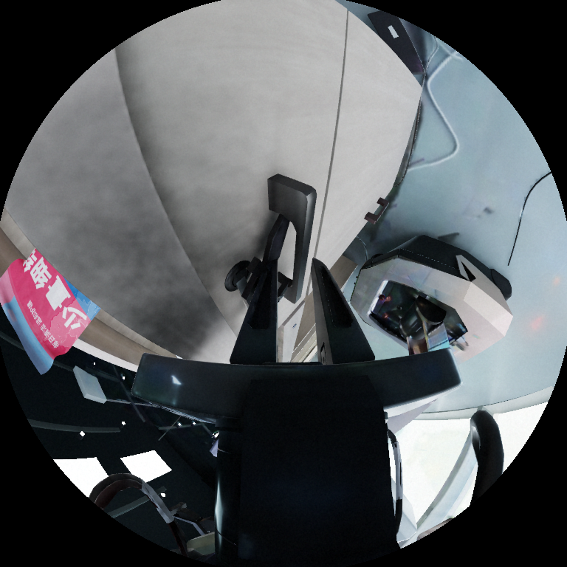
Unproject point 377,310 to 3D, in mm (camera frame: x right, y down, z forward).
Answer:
(405, 116, 790)

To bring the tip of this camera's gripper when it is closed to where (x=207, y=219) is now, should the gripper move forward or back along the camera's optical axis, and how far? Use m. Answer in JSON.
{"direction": "back", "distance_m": 0.046}

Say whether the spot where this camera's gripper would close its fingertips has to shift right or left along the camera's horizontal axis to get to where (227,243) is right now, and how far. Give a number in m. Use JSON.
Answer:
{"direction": "left", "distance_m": 0.035}

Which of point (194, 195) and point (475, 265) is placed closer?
point (194, 195)

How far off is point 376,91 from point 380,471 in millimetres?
240

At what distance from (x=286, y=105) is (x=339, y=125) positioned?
6.2cm

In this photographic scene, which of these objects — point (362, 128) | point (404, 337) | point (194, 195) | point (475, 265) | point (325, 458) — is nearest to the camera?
point (325, 458)

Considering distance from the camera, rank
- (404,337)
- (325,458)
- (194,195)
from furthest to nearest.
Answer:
(404,337) → (194,195) → (325,458)

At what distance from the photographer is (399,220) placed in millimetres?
658

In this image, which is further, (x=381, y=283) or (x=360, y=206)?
(x=381, y=283)

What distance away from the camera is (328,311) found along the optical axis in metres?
0.083

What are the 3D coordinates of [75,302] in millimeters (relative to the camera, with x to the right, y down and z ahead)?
(-222, 20, 130)

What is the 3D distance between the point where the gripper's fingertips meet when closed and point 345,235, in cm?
20.4

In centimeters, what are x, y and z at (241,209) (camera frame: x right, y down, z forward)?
(-2.0, -3.5, 8.9)

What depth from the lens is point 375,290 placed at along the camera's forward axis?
2.263ft

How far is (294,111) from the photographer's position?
0.235 feet

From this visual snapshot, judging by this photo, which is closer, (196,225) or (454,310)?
(196,225)

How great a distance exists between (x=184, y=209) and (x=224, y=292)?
2.49 inches

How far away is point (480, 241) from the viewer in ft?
1.462

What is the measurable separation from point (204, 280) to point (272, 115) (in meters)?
0.085

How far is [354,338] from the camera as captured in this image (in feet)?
0.234

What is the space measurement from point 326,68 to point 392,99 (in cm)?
17.3

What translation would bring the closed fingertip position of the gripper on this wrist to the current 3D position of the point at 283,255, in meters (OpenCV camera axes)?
(-0.007, -0.009, 0.034)

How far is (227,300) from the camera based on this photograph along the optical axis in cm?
12.6

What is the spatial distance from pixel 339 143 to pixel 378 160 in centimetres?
15.8

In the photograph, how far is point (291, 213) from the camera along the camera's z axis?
0.320 ft

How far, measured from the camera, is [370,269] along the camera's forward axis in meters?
0.644
